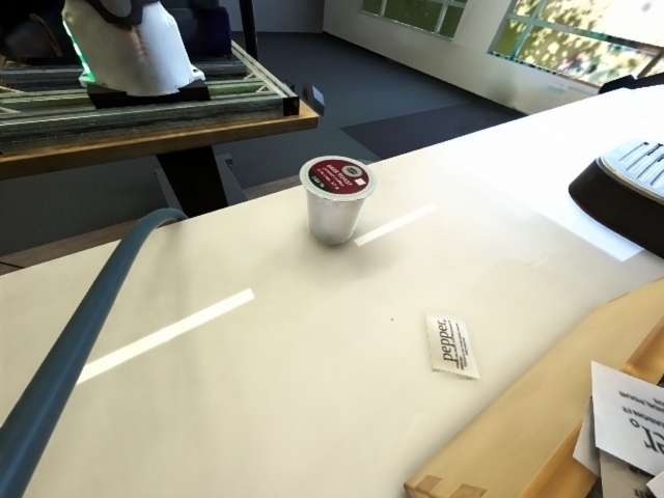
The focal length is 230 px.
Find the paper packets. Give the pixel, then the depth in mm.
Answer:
(631,416), 59 mm

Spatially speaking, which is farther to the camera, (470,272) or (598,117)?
(598,117)

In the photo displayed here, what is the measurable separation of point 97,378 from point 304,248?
0.123 metres

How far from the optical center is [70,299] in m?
0.129

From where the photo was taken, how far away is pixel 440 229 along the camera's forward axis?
200 millimetres

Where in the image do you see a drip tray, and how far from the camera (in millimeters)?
(600, 201), 227 millimeters

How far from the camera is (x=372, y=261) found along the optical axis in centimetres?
16.9

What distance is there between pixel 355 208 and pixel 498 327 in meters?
0.117

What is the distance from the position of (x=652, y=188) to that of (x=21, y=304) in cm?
45.4

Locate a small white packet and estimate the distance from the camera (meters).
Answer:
(449, 358), 0.129 meters

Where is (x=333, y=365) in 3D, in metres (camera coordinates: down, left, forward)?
(0.061, -0.001, 0.122)

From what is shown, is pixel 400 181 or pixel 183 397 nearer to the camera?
pixel 183 397

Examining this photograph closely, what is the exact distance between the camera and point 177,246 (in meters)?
0.159

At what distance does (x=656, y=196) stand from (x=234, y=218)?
34.6 cm

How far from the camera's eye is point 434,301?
15.4cm

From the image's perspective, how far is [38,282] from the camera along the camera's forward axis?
13.3 centimetres

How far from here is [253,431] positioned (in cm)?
10.2

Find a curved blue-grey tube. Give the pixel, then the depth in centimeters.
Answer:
(24, 419), 4.9 centimeters

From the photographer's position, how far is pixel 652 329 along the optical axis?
0.085 metres

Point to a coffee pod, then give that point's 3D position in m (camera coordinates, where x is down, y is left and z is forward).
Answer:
(337,214), at (-0.022, -0.004, 0.149)

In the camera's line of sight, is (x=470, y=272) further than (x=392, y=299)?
Yes

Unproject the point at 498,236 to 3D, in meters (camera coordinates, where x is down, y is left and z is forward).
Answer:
(-0.011, -0.144, 0.203)
